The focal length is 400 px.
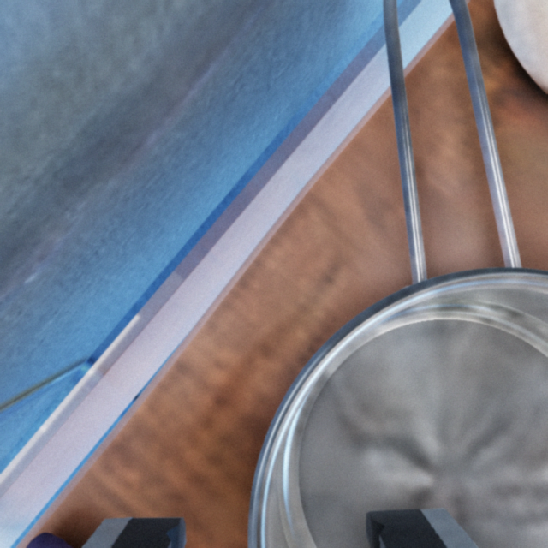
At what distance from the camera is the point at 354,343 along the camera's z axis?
0.10 metres

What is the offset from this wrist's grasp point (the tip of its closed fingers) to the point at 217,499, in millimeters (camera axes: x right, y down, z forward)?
(-15, 4, 24)

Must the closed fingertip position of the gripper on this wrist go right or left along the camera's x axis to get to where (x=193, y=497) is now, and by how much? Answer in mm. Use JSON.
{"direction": "left", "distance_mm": 21}

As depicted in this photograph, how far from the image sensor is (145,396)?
4.11 inches

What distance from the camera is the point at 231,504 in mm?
102

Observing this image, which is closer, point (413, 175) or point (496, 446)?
point (413, 175)

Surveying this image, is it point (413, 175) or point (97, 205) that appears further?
point (97, 205)

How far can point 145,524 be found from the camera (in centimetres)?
7.2

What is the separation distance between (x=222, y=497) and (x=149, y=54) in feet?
0.49

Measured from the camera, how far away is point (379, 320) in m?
0.08

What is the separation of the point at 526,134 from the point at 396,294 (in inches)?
2.77

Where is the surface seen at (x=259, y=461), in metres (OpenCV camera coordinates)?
(-0.003, 0.035, 0.075)

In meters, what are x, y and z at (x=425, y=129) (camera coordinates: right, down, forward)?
(0.042, -0.040, 0.109)

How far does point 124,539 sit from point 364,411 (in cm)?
6.0

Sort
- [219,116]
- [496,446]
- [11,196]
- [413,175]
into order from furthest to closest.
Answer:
[219,116]
[11,196]
[496,446]
[413,175]

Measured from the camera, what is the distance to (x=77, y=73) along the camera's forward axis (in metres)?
0.13

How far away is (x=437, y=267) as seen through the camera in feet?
0.35

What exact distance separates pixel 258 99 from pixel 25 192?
15.0 cm

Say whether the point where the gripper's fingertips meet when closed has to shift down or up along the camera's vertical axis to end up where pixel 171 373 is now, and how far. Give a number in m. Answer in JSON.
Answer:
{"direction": "up", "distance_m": 0.028}

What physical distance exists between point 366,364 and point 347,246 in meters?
0.03

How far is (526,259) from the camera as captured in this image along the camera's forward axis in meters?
0.11

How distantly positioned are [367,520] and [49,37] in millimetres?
146

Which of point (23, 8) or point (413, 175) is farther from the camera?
point (23, 8)

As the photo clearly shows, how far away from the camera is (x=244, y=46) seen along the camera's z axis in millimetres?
193

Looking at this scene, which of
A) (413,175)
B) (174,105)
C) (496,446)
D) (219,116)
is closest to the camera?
(413,175)

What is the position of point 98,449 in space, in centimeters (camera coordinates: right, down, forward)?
(-4.6, 4.6, 10.5)

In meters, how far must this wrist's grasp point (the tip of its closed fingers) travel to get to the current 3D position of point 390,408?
0.04
